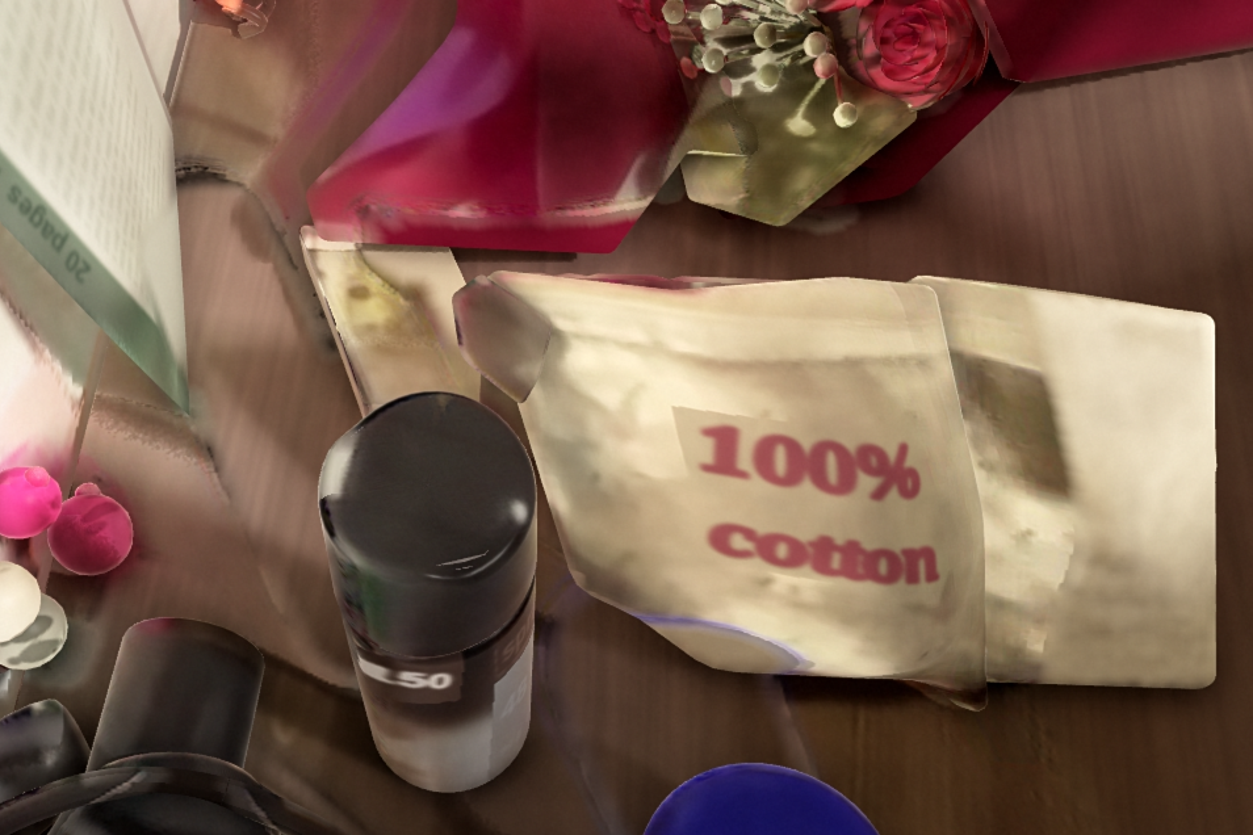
Question: From this photo, how wide is the beige pouch at column 726, row 402 in mm? Reply in plain English.
Answer: The real-world width of the beige pouch at column 726, row 402 is close to 101 mm.

Question: what depth is the beige pouch at column 726, row 402 at
In mm, please. Reply in plain English.
Answer: The beige pouch at column 726, row 402 has a depth from the camera of 318 mm.

Question: Let me know the depth of the small pink ball at column 16, row 500. In mm, please. Reply in plain English.
Answer: The small pink ball at column 16, row 500 appears at a camera distance of 386 mm.

